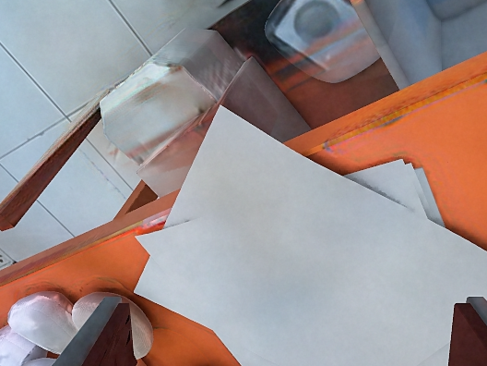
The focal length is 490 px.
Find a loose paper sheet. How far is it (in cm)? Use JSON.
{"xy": [373, 183], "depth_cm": 35.2}
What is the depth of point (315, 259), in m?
0.407
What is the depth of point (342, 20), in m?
1.030
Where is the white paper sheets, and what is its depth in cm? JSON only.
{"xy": [348, 324], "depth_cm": 45.0}
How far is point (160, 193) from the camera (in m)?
1.110
